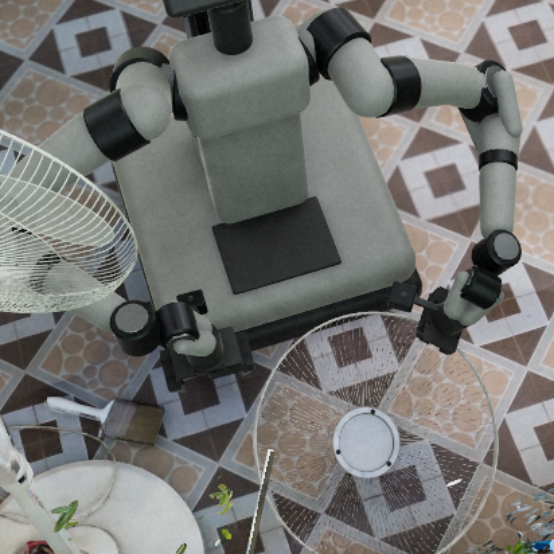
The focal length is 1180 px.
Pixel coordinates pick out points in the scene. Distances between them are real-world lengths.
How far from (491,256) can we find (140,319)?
0.572m

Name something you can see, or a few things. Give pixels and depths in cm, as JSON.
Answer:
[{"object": "paint brush", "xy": [147, 417], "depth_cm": 218.2}]

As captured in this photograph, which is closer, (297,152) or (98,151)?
(98,151)

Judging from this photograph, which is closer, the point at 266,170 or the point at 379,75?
the point at 379,75

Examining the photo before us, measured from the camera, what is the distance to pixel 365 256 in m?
2.107

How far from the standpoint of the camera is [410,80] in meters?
1.819

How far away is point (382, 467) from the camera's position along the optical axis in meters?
2.031

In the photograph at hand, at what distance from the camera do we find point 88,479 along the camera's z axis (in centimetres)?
210.9

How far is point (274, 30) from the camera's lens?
5.966 feet

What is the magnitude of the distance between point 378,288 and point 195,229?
34.7 centimetres

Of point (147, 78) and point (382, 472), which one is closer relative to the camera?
point (147, 78)

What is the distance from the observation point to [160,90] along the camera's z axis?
1732mm

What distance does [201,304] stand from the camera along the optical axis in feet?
5.978

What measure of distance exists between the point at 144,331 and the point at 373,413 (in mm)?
548

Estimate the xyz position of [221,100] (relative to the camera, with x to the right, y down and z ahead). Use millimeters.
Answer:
(-82, -262, 1804)

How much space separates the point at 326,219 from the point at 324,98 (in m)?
0.275

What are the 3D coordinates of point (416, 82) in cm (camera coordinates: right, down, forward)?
(21.3, -29.5, 182.7)

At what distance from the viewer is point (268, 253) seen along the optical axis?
2118 millimetres
